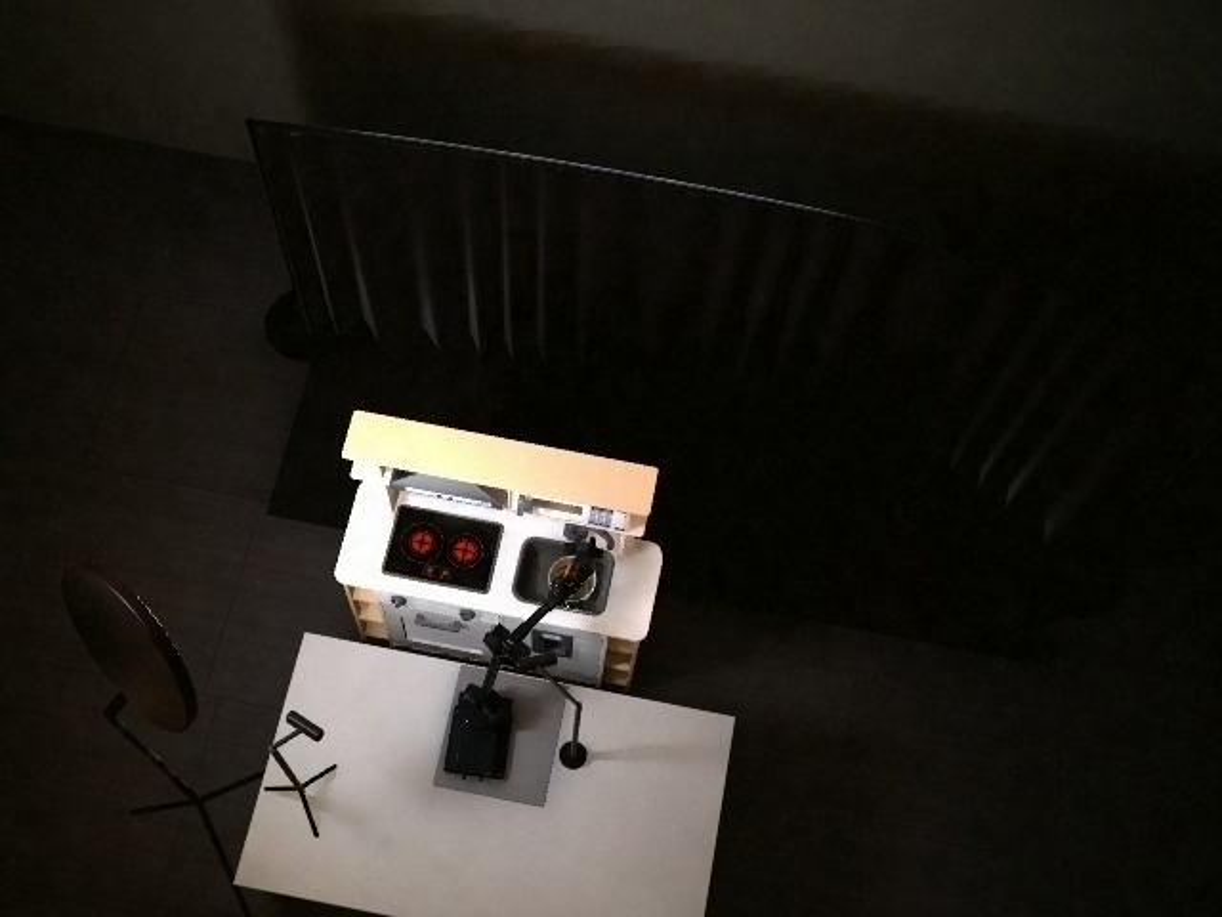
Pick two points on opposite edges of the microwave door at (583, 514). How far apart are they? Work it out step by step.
True span ≈ 26.9 cm
Edges: (511, 502), (624, 522)
Apparent span = √((624 - 511)² + (522 - 502)²) = 115 px
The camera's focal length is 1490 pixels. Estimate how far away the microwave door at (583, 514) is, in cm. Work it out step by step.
Distance from the camera = focal length × true span / apparent span = 1490 × 26.9 / 115 = 348.5 cm
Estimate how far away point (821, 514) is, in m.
4.466
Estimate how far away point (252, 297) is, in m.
4.678
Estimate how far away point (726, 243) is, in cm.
389.7
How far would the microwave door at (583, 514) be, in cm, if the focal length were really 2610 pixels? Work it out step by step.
Distance from the camera = focal length × true span / apparent span = 2610 × 26.9 / 115 = 610.5 cm
